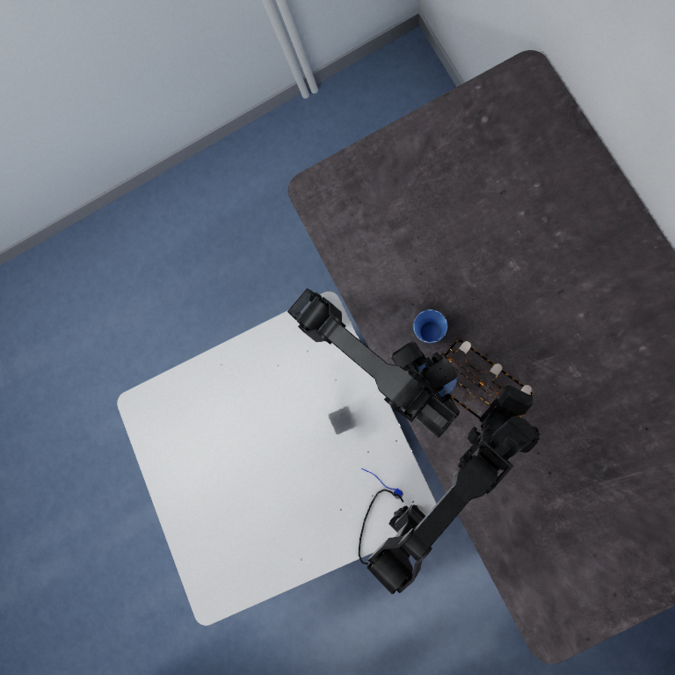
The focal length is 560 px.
range to pixel (186, 482): 155 cm
the gold cup rack at (463, 348) to pixel (532, 238) straight line: 39 cm
true distance the blue cup at (430, 326) to pixel (659, 454): 63 cm
pixel (532, 238) z-depth: 147 cm
the gold cup rack at (463, 348) depth (from camera): 131 cm
dist pixel (530, 339) to pixel (511, 210): 35 cm
